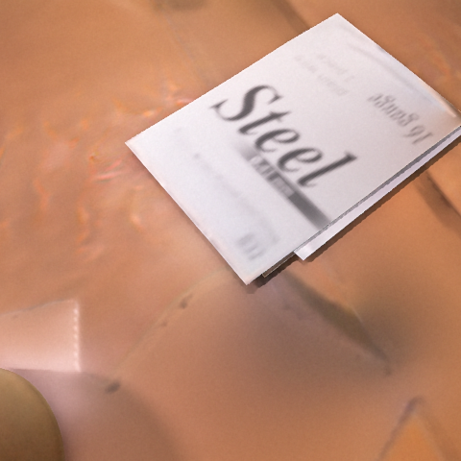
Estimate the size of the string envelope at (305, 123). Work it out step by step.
Real span ≈ 14.5 cm
Edges: (186, 214), (394, 57)
Apparent span = √((394 − 186)² + (214 − 57)²) = 261 px
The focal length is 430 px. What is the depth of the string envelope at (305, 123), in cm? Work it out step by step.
Depth = focal length × real span / apparent span = 430 × 14.5 / 261 = 23.9 cm
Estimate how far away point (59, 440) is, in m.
0.177
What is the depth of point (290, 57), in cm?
24.6
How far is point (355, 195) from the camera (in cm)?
20.8
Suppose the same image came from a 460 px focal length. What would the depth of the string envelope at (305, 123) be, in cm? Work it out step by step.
Depth = focal length × real span / apparent span = 460 × 14.5 / 261 = 25.6 cm
